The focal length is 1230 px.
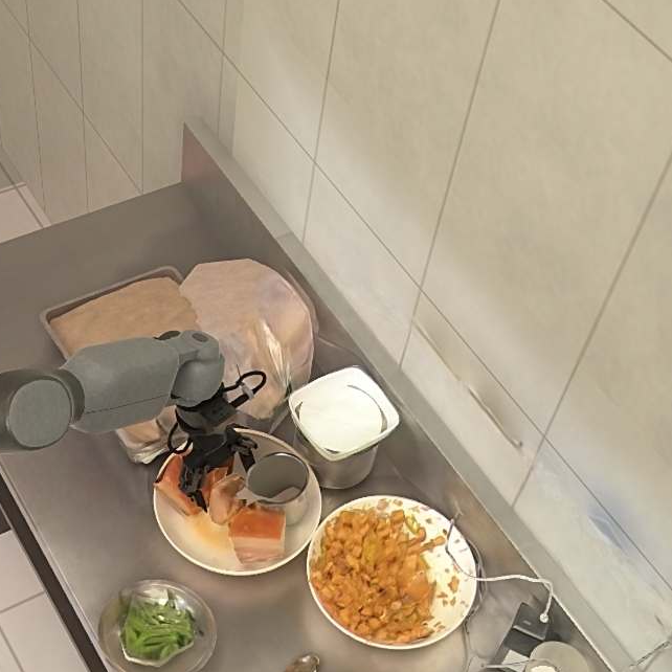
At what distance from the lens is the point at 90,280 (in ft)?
7.25

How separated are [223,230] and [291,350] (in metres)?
0.39

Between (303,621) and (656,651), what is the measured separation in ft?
1.72

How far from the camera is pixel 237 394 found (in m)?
1.98

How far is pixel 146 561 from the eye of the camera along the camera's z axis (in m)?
1.87

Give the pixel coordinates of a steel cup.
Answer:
(262, 477)

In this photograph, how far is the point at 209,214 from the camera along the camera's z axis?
2333mm

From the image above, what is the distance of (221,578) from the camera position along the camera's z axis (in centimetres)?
186.4

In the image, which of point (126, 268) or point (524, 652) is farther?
point (126, 268)

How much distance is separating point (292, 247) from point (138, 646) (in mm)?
735

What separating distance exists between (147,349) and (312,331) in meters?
0.58

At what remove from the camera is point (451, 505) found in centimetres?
191.1

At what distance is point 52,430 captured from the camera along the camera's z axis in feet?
4.54

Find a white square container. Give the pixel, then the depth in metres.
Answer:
[342, 423], 1.977 metres

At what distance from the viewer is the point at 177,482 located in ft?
6.17

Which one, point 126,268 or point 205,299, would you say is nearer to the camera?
point 205,299

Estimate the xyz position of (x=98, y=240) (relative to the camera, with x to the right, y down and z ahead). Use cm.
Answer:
(-43.7, -17.6, 227.5)

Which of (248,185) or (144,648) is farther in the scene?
(248,185)

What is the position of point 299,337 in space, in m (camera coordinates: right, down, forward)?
(-0.059, 0.003, 2.026)
